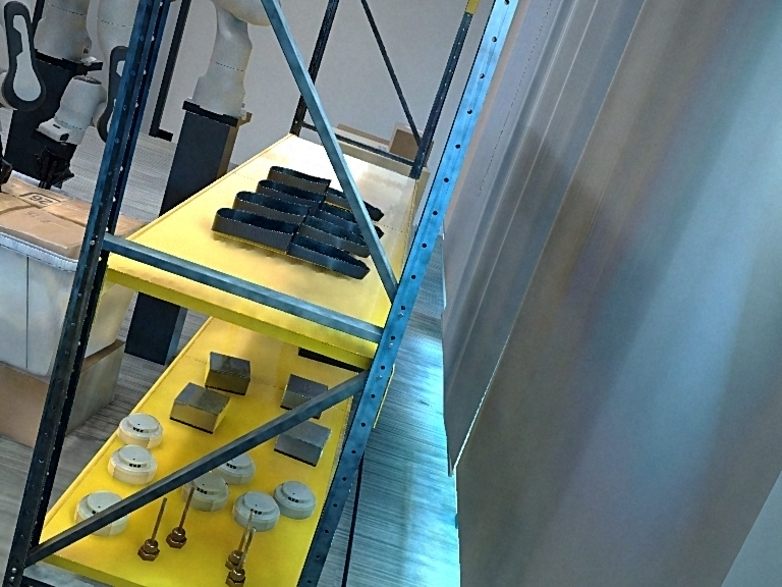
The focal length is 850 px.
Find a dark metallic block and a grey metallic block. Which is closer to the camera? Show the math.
Dark metallic block: pixel (222, 380), depth: about 223.1 cm
Grey metallic block: pixel (197, 407), depth: about 200.6 cm
Comparison: 200.6 < 223.1
Closer: grey metallic block
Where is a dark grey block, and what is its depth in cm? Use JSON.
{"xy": [303, 445], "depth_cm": 203.3}
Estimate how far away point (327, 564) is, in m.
2.084
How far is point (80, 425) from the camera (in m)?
2.294
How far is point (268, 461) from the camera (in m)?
2.002
